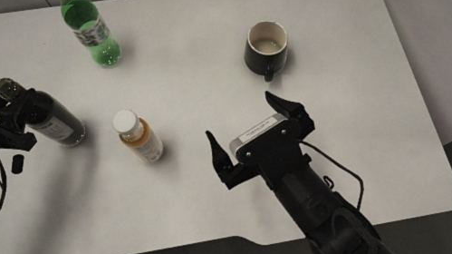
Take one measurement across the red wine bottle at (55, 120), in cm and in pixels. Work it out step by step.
Physical size ≈ 6.4 cm
Edges: (46, 136), (64, 106)
Apparent size = √((64 - 46)² + (136 - 106)²) = 35 px
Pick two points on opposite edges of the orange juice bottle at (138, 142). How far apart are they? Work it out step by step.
Physical size ≈ 5.0 cm
Edges: (129, 150), (153, 131)
Apparent size = √((153 - 129)² + (150 - 131)²) = 31 px
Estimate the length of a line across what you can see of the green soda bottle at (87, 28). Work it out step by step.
Physical size ≈ 6.0 cm
Edges: (75, 36), (103, 20)
Apparent size = √((103 - 75)² + (36 - 20)²) = 32 px
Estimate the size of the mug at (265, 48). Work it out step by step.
Physical size ≈ 11.6 cm
Edges: (261, 75), (271, 20)
Apparent size = √((271 - 261)² + (75 - 20)²) = 56 px
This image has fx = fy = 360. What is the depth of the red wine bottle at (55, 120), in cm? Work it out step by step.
Distance from the camera = focal length × physical size / apparent size = 360 × 6.4 / 35 = 65.8 cm
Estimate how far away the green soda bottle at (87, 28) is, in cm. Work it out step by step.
Distance from the camera = focal length × physical size / apparent size = 360 × 6.0 / 32 = 67.5 cm
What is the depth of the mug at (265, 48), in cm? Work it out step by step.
Distance from the camera = focal length × physical size / apparent size = 360 × 11.6 / 56 = 74.6 cm
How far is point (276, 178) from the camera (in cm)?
42.4
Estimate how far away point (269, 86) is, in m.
0.788
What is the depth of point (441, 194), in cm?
69.8
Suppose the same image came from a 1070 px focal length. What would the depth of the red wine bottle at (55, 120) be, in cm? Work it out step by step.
Distance from the camera = focal length × physical size / apparent size = 1070 × 6.4 / 35 = 195.7 cm
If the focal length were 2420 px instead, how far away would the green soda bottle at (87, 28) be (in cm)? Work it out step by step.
Distance from the camera = focal length × physical size / apparent size = 2420 × 6.0 / 32 = 453.8 cm
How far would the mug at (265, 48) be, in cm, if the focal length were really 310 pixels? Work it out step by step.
Distance from the camera = focal length × physical size / apparent size = 310 × 11.6 / 56 = 64.2 cm
